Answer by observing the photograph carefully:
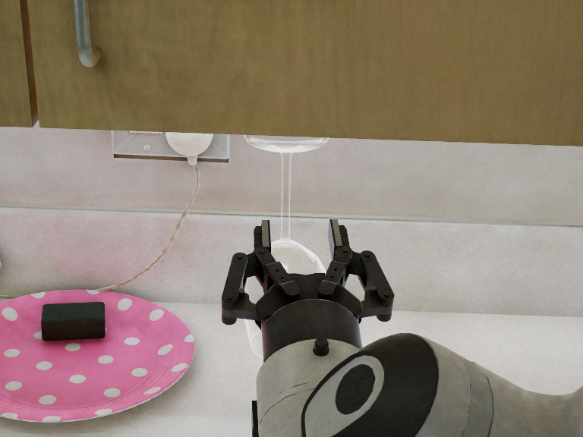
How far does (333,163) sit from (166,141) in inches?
6.46

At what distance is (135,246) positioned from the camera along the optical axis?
3.460 ft

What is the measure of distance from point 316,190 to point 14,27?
47.1 cm

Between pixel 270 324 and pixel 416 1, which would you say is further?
pixel 270 324

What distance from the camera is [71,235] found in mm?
1053

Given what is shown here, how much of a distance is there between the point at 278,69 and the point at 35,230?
0.520 meters

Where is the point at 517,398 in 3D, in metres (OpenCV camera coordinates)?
(0.140, 0.112, 0.640)

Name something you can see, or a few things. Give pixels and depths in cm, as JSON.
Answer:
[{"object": "white cord", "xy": [196, 184], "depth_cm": 101.1}, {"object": "black block", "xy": [64, 315], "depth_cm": 100.1}, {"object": "pink patterned plate", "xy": [96, 382], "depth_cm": 94.3}]

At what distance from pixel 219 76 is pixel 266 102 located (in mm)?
32

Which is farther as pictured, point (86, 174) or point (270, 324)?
point (86, 174)

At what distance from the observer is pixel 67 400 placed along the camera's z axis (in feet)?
3.005

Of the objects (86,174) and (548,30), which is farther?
(86,174)

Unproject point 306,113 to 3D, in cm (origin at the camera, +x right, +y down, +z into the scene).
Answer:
(0.9, -6.3, 61.9)

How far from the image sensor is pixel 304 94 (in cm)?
61.3

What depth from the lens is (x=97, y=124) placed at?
0.628 meters

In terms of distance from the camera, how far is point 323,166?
101.7cm

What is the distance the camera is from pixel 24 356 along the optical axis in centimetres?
97.7

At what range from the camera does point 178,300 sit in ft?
3.546
